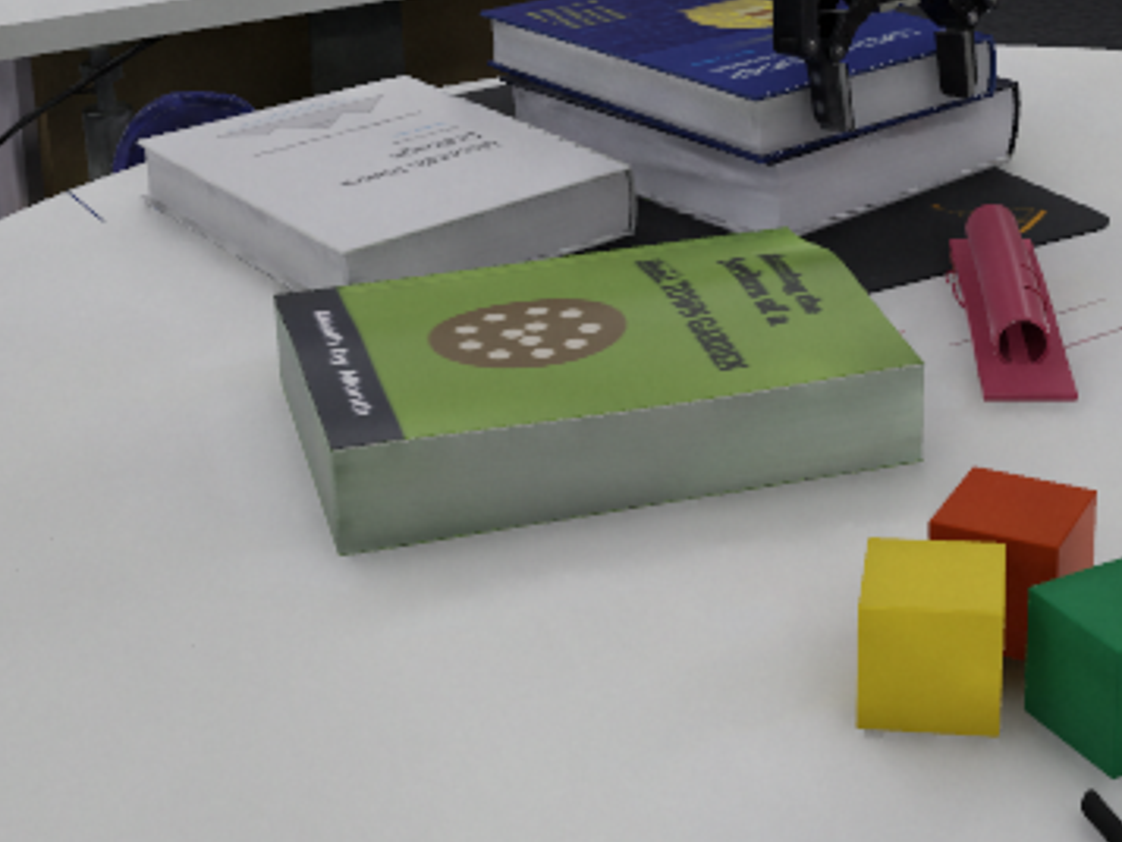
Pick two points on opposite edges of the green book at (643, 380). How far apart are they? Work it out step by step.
Physical size ≈ 26.5 cm
Edges: (295, 426), (910, 345)
Size in pixels = √((910 − 295)² + (426 − 345)²) = 620 px
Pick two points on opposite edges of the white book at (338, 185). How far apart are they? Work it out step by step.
Physical size ≈ 25.9 cm
Edges: (154, 209), (596, 152)
Size in pixels = √((596 − 154)² + (209 − 152)²) = 446 px
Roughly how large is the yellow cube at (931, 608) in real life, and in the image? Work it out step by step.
Physical size ≈ 6.7 cm
Edges: (926, 731), (934, 540)
Size in pixels = √((934 − 926)² + (731 − 540)²) = 191 px
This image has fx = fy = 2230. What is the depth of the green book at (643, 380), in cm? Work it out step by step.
Depth = focal length × physical size / size in pixels = 2230 × 26.5 / 620 = 95.3 cm
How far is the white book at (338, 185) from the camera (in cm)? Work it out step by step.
Depth = focal length × physical size / size in pixels = 2230 × 25.9 / 446 = 129.5 cm
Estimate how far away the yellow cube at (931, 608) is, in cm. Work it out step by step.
Depth = focal length × physical size / size in pixels = 2230 × 6.7 / 191 = 78.2 cm
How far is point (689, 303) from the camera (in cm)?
101.3
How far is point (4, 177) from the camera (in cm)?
185.1
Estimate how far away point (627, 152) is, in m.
1.302
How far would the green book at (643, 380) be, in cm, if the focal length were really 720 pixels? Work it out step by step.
Depth = focal length × physical size / size in pixels = 720 × 26.5 / 620 = 30.8 cm
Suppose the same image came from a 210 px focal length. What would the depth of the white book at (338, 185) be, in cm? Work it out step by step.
Depth = focal length × physical size / size in pixels = 210 × 25.9 / 446 = 12.2 cm
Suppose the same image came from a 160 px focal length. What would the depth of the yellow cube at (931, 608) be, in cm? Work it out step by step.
Depth = focal length × physical size / size in pixels = 160 × 6.7 / 191 = 5.6 cm
